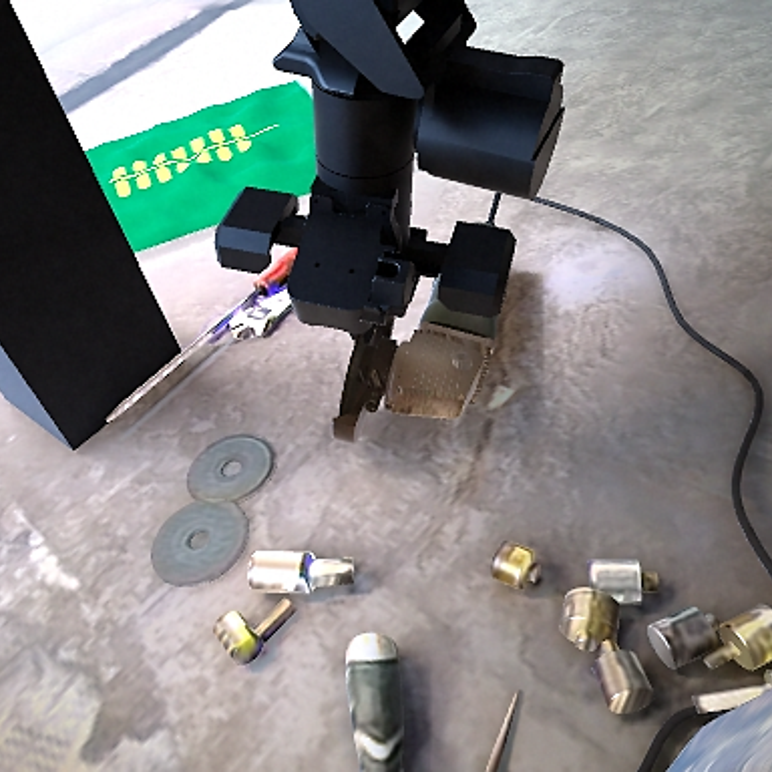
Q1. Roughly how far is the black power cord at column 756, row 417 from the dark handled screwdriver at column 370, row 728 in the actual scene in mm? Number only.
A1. 341

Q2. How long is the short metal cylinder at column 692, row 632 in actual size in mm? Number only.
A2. 38

